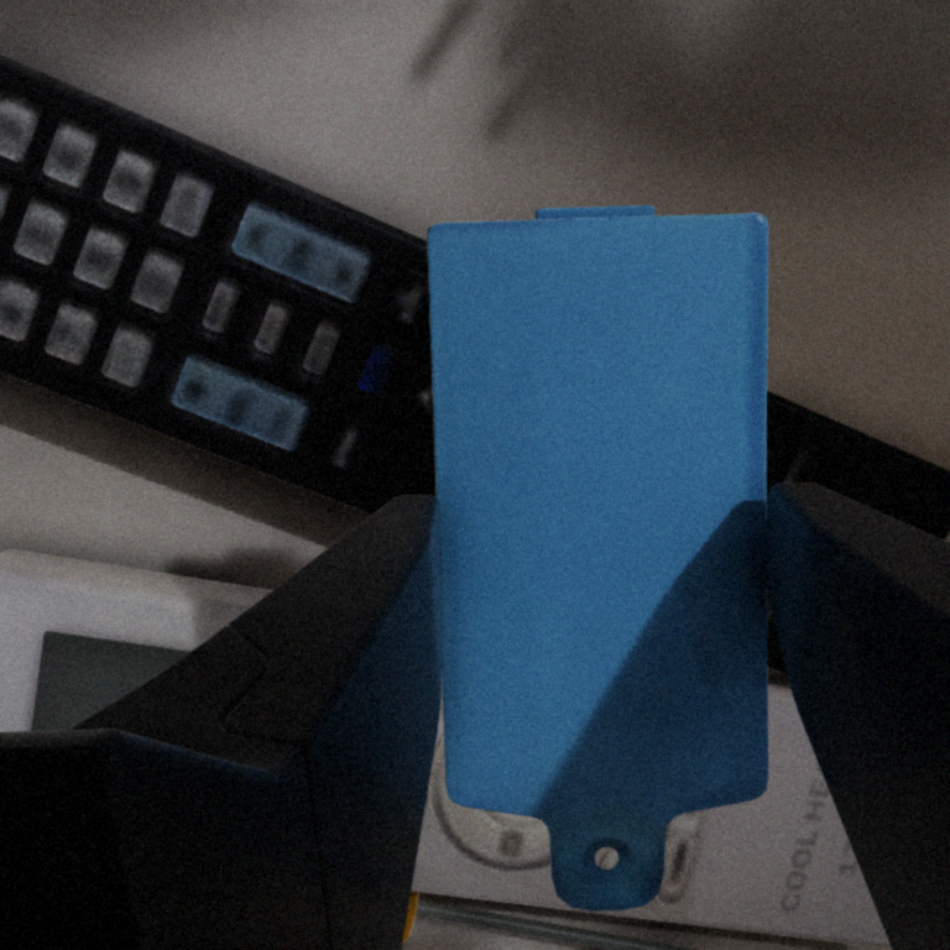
If the gripper moves 44 millimeters in the direction it points, is it still short of the yellow screwdriver, or not? (Y/N) Answer: Y
In the picture from the camera on the wrist, what's the up/down difference between the yellow screwdriver and the gripper's direction line? (in millimetres) Answer: That's 129 millimeters down, gripper frame.
